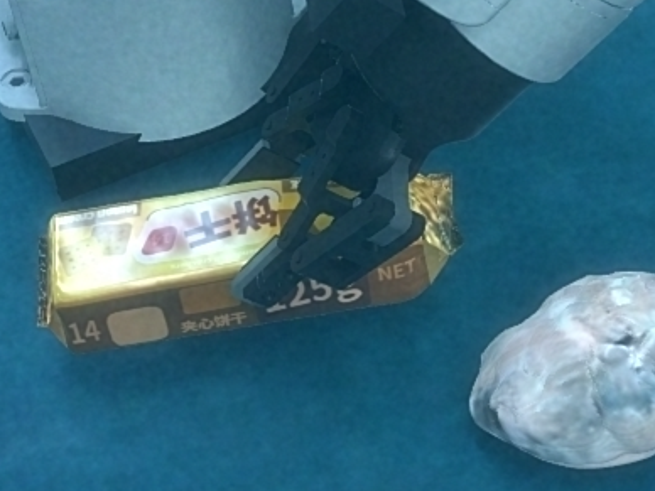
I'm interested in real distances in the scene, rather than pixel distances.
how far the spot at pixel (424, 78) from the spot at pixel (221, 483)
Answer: 0.218 metres
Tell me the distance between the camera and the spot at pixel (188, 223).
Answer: 0.708 metres
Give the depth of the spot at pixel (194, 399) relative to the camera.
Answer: 0.740 metres
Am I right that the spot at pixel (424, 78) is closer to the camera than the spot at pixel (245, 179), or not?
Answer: yes
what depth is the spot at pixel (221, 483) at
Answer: 0.707 metres
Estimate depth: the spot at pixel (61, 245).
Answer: 0.706 metres
